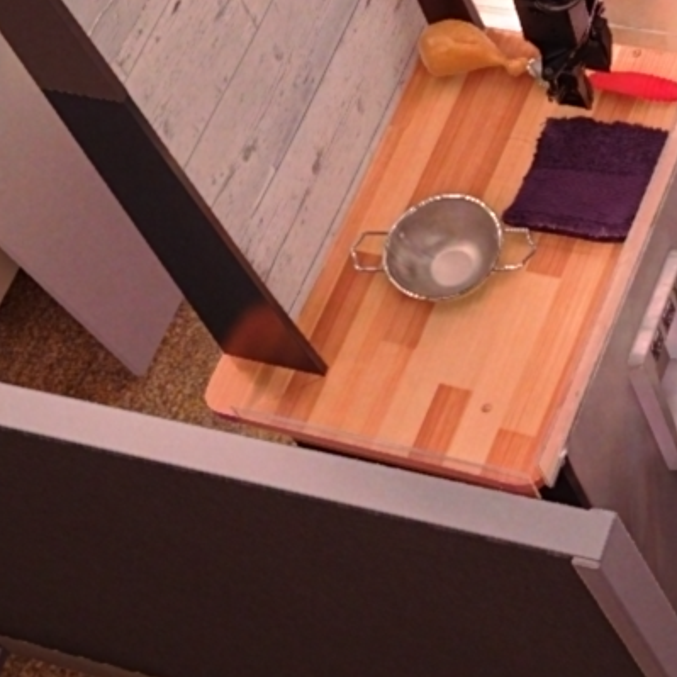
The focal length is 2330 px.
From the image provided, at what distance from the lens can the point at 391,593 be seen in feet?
5.529

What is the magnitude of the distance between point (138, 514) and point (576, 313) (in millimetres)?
359

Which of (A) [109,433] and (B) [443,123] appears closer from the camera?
(A) [109,433]

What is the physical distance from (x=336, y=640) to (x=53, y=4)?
25.36 inches

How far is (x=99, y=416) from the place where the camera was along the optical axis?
5.375 ft

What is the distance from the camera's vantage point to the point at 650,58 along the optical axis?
1.842 metres

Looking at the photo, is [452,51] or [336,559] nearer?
[336,559]

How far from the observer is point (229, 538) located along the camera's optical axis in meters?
1.709

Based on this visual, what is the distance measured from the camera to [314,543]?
1642 mm

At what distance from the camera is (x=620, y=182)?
5.827 ft

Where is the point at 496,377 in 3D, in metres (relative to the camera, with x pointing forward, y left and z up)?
(1.733, -0.117, -0.029)

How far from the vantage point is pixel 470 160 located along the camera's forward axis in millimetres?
1847

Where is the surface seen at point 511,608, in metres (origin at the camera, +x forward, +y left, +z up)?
(1.611, -0.119, -0.186)

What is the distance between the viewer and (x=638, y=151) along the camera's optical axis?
1781 millimetres

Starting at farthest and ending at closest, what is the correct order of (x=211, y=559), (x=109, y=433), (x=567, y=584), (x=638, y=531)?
(x=638, y=531) → (x=211, y=559) → (x=109, y=433) → (x=567, y=584)

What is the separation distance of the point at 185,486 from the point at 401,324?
0.248 meters

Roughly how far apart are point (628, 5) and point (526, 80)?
19.0 centimetres
